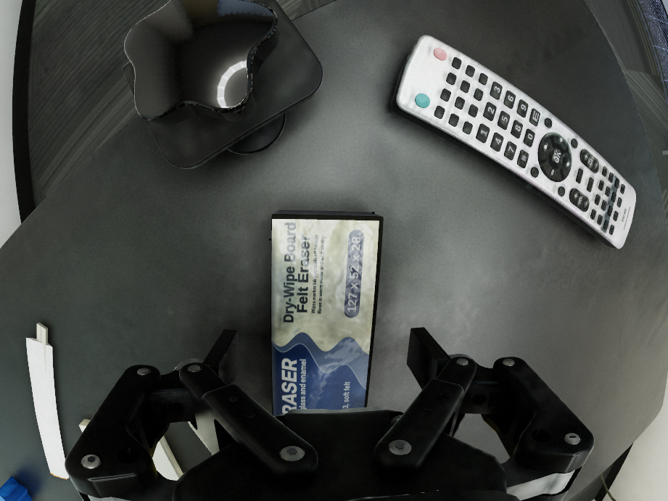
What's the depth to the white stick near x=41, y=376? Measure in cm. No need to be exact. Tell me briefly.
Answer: Close to 17 cm.
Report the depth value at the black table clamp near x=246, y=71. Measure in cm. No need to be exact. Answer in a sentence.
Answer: Its depth is about 7 cm.
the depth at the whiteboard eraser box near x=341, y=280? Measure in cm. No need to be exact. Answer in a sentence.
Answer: The whiteboard eraser box near x=341, y=280 sits about 15 cm away.
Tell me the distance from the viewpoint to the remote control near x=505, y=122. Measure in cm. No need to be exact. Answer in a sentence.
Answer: I'd say 15 cm.
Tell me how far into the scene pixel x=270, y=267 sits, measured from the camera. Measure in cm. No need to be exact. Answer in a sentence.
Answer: Pixel x=270, y=267 sits about 18 cm away.
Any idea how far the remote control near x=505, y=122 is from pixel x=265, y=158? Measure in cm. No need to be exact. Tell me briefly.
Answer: Close to 13 cm.
